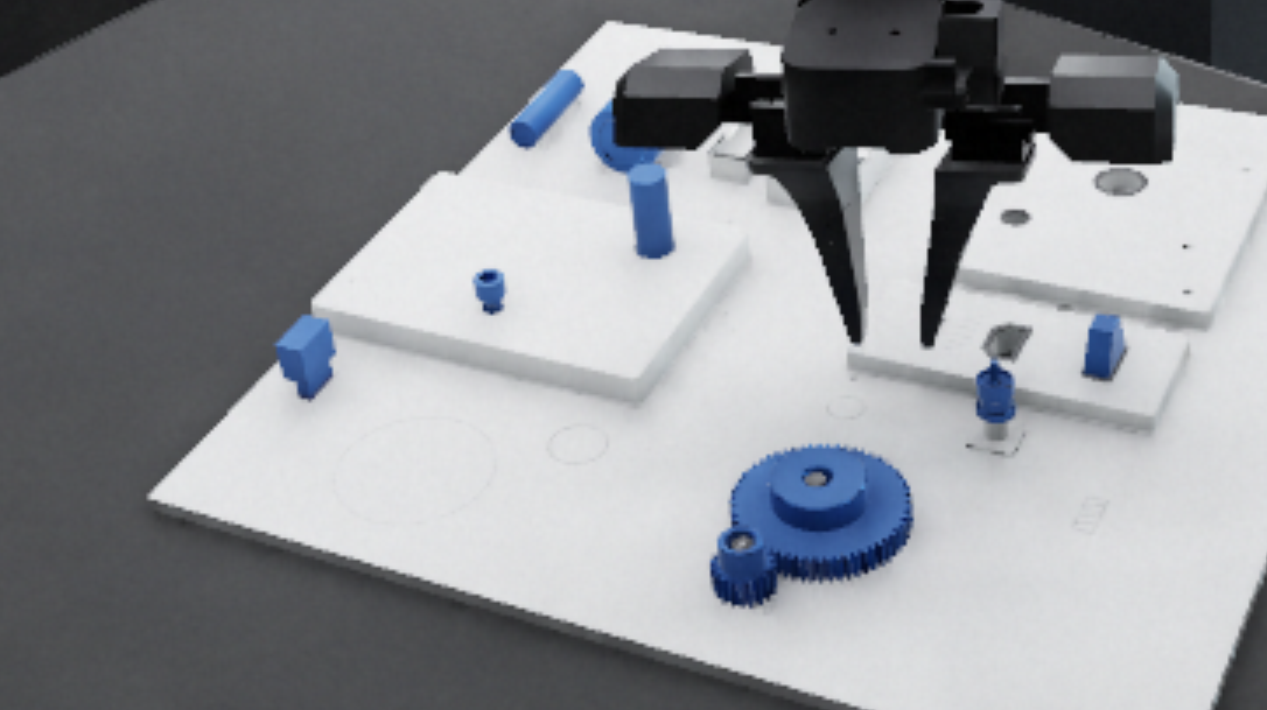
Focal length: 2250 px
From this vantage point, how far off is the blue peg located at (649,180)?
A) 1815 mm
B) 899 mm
B
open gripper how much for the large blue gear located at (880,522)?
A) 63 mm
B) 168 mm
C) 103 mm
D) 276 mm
A
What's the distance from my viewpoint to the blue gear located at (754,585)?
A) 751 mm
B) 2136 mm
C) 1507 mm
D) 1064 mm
A
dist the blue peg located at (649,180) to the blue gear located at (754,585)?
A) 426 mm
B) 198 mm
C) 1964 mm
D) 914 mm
B
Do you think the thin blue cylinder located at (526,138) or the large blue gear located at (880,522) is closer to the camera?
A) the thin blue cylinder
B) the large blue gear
B
